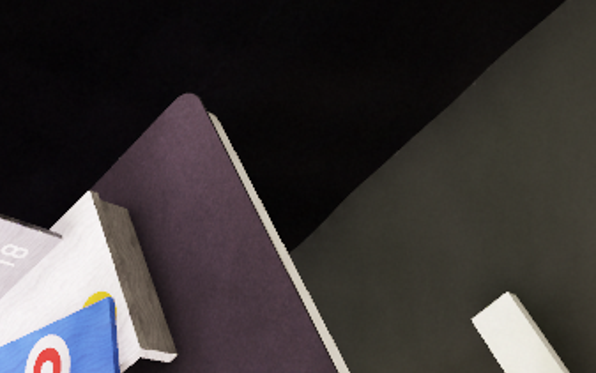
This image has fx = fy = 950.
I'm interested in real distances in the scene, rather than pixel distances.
The segment joining the spot at pixel (310,250) and the spot at pixel (593,149) has a length of 51 centimeters.
Looking through the camera, the spot at pixel (593,149) is about 144 centimeters away.
From where the picture was taken, the spot at pixel (310,250) is about 171 centimeters away.
